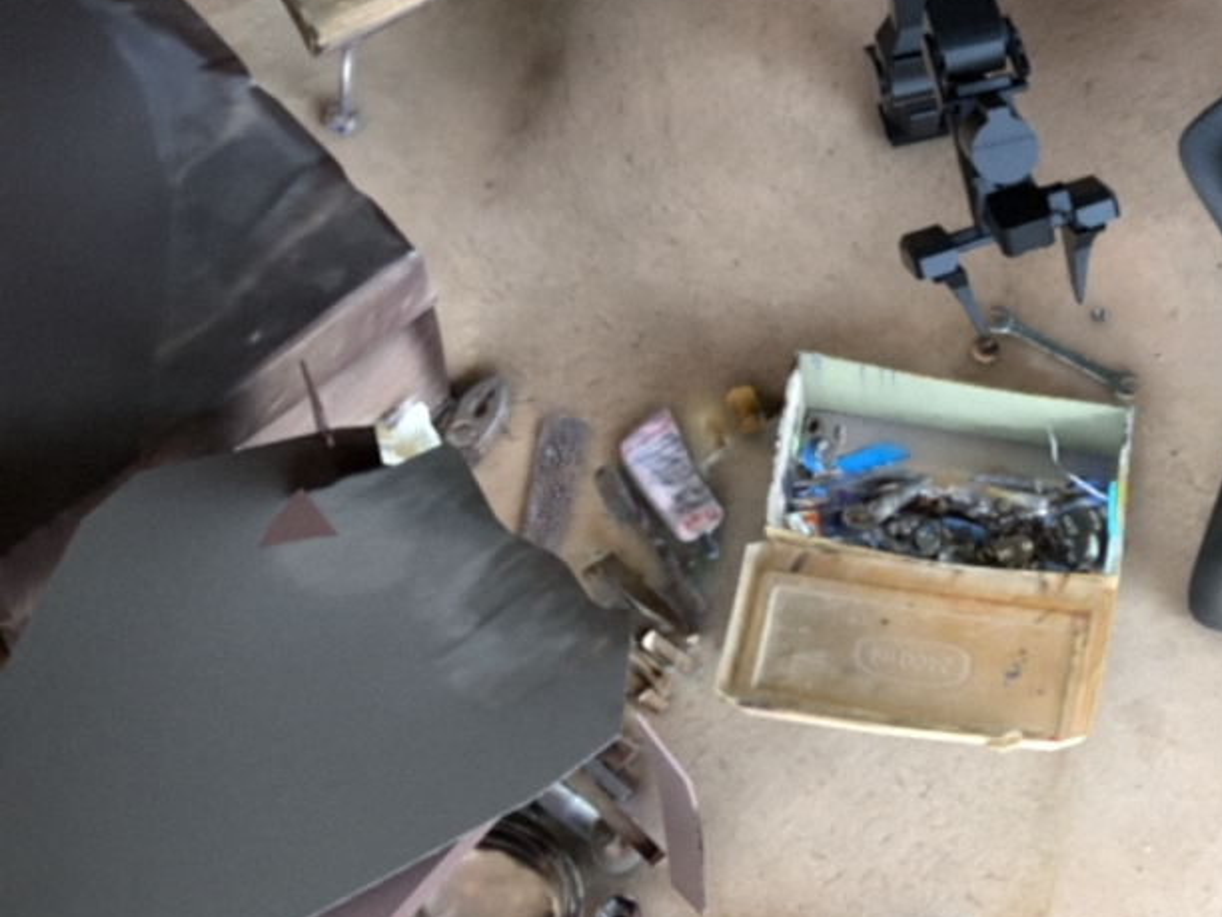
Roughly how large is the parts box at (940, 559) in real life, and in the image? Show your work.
Physical span ≈ 31.3 cm
Edges: (765, 529), (1115, 590)
Span in the image = √((1115 - 765)² + (590 - 529)²) = 355 px
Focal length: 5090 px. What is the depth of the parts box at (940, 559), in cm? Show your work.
Depth = focal length × physical span / span in the image = 5090 × 31.3 / 355 = 448.8 cm
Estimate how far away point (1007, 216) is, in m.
4.311
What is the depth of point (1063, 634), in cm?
445.7
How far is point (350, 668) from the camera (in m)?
4.111
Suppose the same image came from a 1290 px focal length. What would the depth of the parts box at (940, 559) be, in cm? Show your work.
Depth = focal length × physical span / span in the image = 1290 × 31.3 / 355 = 113.7 cm
